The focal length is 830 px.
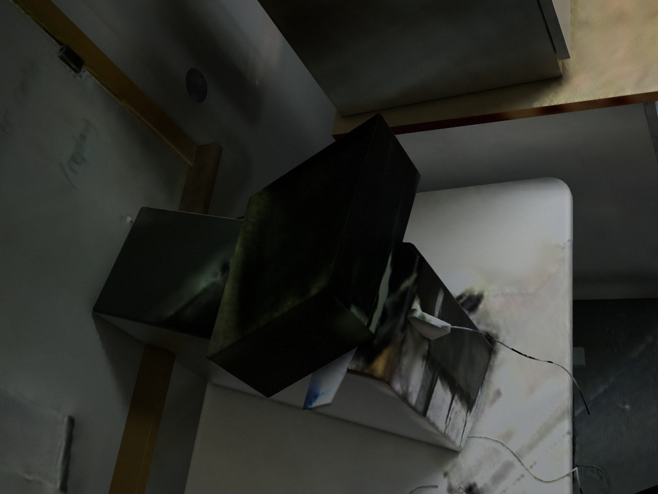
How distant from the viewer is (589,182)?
1.746 meters

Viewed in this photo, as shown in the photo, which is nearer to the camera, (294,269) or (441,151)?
(294,269)

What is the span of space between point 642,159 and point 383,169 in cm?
70.7

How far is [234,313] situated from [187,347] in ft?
1.304

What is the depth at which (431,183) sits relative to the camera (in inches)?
73.13

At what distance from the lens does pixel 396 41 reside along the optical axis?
1507 millimetres

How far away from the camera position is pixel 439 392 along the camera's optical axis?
4.420 ft

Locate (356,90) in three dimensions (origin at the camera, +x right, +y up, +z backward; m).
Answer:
(0.054, 0.311, -1.648)

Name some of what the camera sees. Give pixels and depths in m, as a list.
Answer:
- rectangular box (434, 399): 1.335 m
- black box (301, 229): 1.140 m

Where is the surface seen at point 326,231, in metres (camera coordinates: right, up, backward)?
(-0.003, 0.021, -1.119)

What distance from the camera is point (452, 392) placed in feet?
4.550

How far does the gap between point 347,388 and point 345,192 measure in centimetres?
34.9

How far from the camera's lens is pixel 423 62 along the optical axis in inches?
60.97

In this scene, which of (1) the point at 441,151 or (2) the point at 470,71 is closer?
(2) the point at 470,71

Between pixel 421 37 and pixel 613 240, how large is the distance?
0.771 metres

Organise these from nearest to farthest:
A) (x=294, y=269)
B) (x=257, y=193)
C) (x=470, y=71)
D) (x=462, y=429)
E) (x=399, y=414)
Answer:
(x=294, y=269) < (x=257, y=193) < (x=399, y=414) < (x=462, y=429) < (x=470, y=71)

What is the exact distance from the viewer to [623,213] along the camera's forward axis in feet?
6.026

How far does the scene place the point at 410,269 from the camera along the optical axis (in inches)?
48.64
